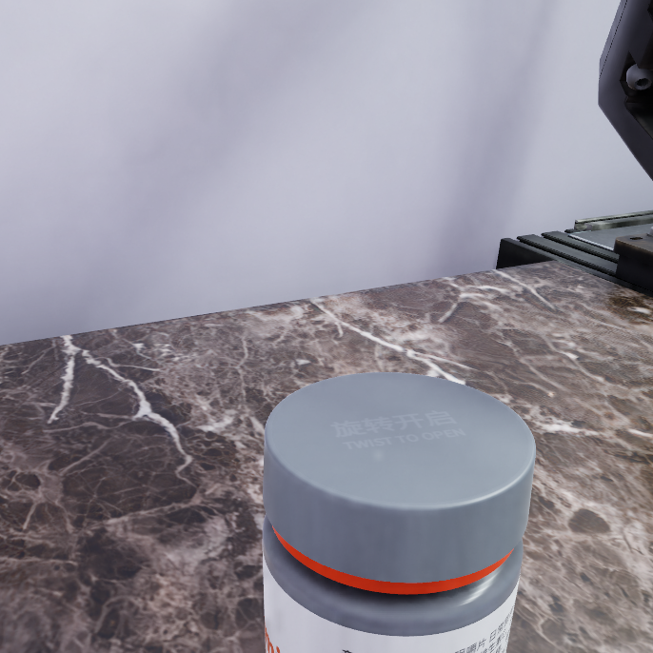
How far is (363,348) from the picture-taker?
44.7cm

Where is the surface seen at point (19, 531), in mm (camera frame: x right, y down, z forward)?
(-122, 81, 273)

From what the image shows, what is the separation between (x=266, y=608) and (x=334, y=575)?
3.0cm

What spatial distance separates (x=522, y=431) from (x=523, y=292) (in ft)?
1.42

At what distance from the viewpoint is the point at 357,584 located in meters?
0.12

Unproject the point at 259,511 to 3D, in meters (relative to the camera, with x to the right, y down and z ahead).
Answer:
(-0.028, 0.077, 0.288)

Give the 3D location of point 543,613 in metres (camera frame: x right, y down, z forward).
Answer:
(0.074, 0.098, 0.238)

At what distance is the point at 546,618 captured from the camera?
0.775 ft

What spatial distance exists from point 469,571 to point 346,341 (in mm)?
341

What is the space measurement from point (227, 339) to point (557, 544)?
0.25 m

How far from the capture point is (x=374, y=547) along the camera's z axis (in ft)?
0.38

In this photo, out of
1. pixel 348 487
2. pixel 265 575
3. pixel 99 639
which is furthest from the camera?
pixel 99 639

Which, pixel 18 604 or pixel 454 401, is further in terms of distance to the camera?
pixel 18 604

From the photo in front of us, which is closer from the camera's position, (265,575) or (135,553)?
(265,575)

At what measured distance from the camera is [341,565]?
118mm

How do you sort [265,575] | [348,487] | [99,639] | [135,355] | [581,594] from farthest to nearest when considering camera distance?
[135,355], [581,594], [99,639], [265,575], [348,487]

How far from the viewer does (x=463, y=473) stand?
4.75 inches

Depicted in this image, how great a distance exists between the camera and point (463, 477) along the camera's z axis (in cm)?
12.0

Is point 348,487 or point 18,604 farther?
point 18,604

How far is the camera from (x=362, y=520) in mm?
113

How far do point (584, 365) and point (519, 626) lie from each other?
0.23 meters

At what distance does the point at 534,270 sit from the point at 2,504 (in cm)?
45.4

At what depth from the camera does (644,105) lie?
17.2 centimetres
